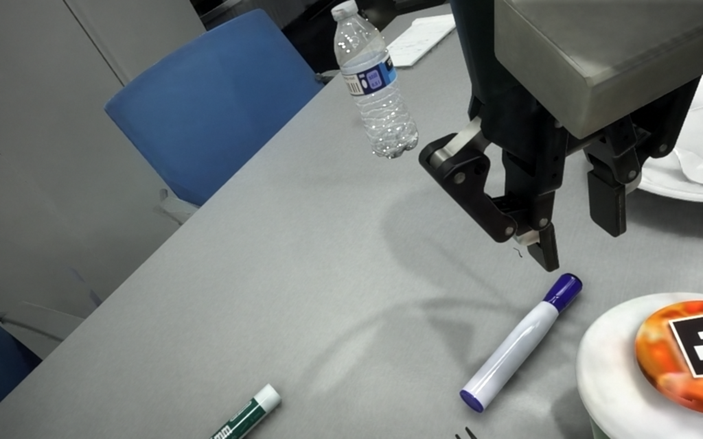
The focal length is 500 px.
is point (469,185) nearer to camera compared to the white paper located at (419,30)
Yes
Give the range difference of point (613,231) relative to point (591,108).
6.8 in
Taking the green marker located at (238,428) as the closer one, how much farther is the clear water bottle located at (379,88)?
8.1 in
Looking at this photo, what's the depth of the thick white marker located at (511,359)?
13.6 in
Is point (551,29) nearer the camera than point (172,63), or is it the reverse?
Point (551,29)
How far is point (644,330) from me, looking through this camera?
10.2 in
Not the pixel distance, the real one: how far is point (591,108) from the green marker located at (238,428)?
14.6 in
